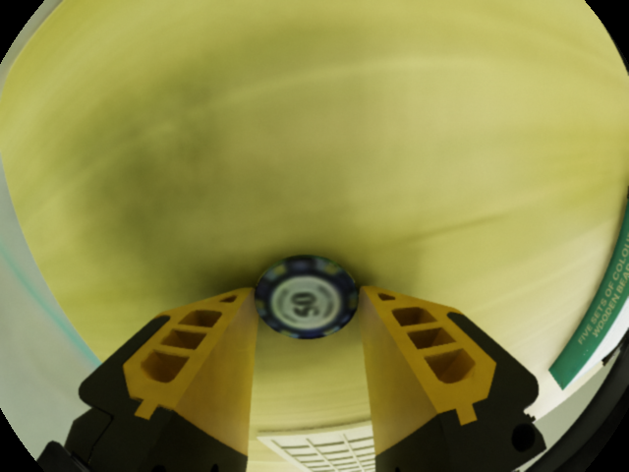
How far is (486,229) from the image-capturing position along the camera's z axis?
8.5 cm

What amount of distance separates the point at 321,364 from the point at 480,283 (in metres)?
0.086

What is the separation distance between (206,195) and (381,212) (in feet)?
0.195

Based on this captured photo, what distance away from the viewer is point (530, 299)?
0.104 metres

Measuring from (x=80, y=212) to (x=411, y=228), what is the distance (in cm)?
14.2

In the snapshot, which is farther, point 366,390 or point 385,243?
point 366,390

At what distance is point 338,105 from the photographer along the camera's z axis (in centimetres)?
6.7

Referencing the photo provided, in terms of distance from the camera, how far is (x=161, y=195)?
76 mm

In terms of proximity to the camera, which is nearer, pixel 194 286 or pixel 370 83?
pixel 370 83

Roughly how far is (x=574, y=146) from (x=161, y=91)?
0.595ft

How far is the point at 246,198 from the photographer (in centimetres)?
7.8

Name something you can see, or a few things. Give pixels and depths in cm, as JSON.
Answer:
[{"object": "poker chip", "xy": [324, 296], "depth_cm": 9.0}, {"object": "teal game box", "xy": [561, 364], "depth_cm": 13.4}]

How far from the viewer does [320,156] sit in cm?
7.3

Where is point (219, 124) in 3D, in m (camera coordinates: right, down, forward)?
(-0.030, -0.035, 0.068)

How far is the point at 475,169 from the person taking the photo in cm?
7.5

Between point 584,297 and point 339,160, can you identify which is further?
point 584,297

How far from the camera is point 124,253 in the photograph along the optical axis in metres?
0.085

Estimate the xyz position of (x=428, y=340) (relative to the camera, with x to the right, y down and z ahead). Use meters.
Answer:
(0.032, 0.029, 0.060)
